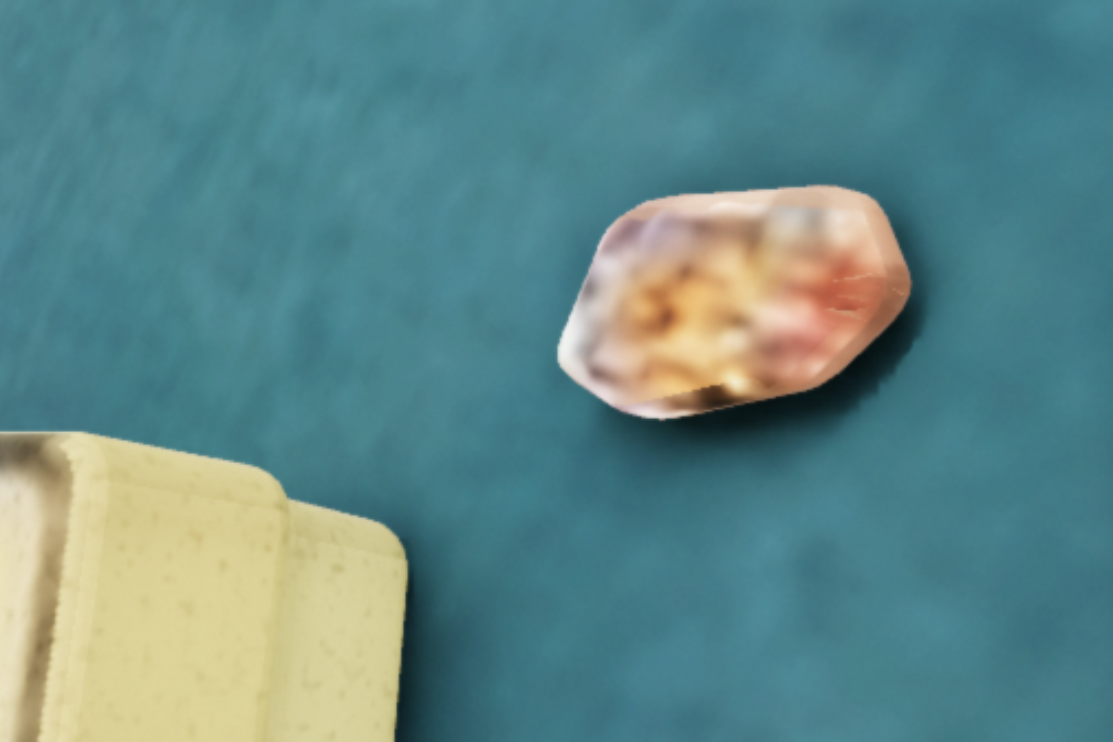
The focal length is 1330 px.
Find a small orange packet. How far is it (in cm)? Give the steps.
Location: (704, 342)
Edge pixels: (564, 329), (903, 261)
Span in the image = √((903 − 564)² + (329 − 261)²) = 346 px
Physical span ≈ 4.5 cm
Depth = focal length × physical span / span in the image = 1330 × 4.5 / 346 = 17.3 cm
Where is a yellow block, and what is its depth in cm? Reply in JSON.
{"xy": [115, 663], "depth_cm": 16.7}
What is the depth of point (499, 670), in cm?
20.0
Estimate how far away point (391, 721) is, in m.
0.210
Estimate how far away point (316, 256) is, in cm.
24.1
